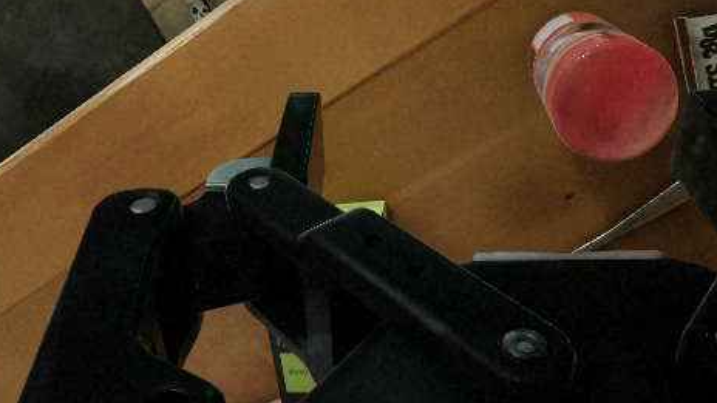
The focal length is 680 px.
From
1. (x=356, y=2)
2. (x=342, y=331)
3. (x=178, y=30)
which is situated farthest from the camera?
(x=178, y=30)

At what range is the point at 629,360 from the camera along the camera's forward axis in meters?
0.09

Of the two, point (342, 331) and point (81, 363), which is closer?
point (81, 363)

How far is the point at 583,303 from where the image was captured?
95 millimetres

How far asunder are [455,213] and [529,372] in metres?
0.37

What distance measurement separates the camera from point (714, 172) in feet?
0.47

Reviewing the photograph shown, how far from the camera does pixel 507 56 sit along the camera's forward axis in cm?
40.6

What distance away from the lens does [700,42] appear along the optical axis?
35.9cm

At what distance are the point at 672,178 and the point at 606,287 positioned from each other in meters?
0.36

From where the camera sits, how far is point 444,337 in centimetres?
8.2

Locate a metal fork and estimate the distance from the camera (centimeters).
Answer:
(666, 198), 41.7 centimeters

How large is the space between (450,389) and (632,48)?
23.3 centimetres

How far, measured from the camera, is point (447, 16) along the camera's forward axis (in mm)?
403

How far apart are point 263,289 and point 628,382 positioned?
65 millimetres

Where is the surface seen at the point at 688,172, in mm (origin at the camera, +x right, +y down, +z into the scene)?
(77, -7, 155)

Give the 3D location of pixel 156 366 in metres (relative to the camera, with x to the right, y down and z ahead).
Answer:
(-0.024, 0.020, 0.084)

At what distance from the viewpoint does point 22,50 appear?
4.584 feet

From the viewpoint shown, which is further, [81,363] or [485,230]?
[485,230]
